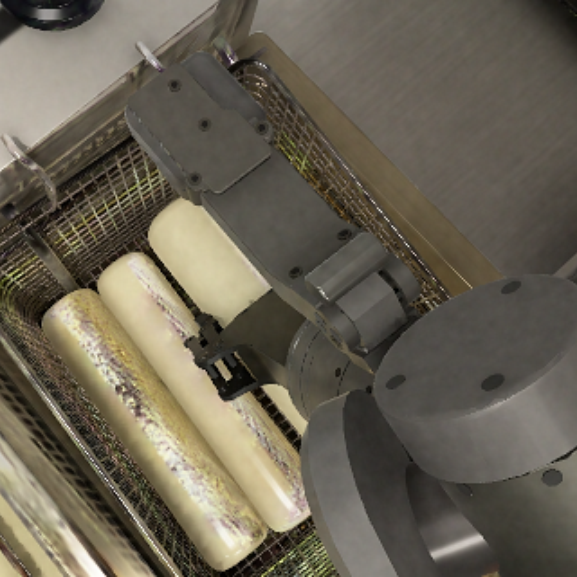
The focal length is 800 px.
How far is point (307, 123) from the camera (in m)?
0.42
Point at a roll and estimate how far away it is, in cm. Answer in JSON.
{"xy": [226, 511], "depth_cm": 44.7}
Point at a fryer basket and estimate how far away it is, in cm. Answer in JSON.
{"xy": [31, 354], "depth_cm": 42.7}
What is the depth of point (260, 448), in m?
0.46
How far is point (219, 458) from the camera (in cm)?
46.9
